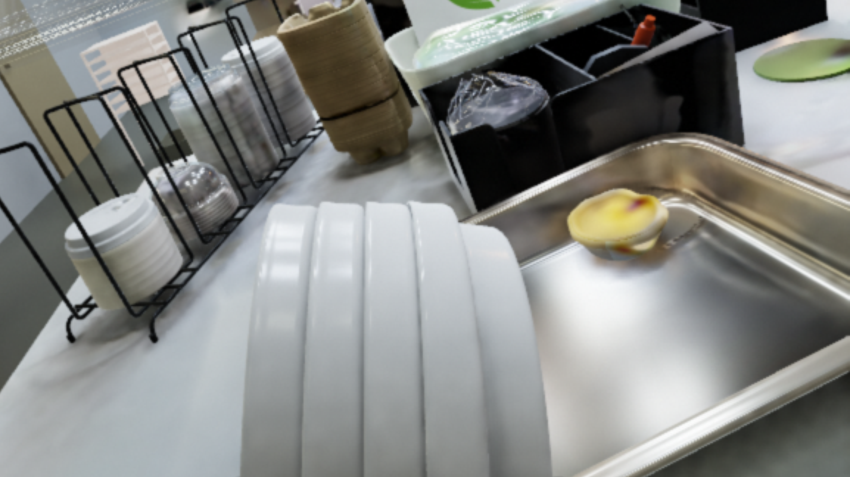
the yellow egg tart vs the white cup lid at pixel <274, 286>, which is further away the yellow egg tart
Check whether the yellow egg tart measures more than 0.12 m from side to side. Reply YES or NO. NO
